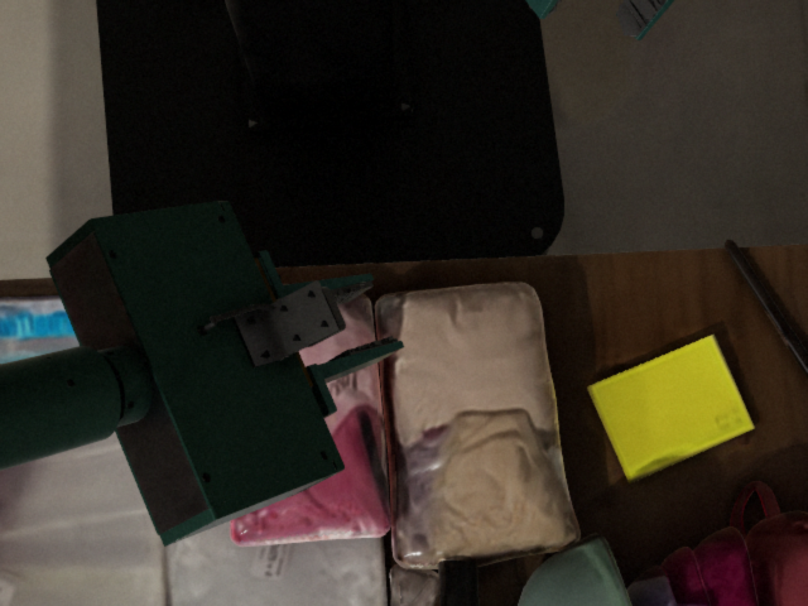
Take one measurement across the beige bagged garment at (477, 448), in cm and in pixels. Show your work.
Physical span ≈ 19.5 cm
Opposite edges: (462, 286), (488, 564)
Span in the image = √((488 − 462)² + (564 − 286)²) = 279 px
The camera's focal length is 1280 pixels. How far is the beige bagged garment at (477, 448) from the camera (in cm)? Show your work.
Distance = focal length × physical span ÷ span in the image = 1280 × 19.5 ÷ 279 = 89.5 cm
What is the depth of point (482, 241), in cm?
132.3
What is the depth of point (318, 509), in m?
0.881
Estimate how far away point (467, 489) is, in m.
0.893
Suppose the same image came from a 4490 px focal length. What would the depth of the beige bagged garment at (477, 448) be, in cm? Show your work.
Distance = focal length × physical span ÷ span in the image = 4490 × 19.5 ÷ 279 = 313.8 cm
